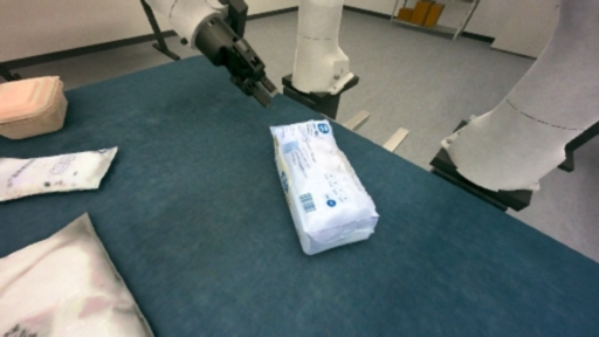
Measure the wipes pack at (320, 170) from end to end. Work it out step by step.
Real size: about 21.6 cm
Edge pixels: (305, 121), (344, 244)
Apparent size = sqrt((344 - 305)^2 + (244 - 121)^2) = 129 px
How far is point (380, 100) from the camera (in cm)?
208.1
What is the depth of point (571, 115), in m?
0.28
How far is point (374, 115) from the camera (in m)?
1.89
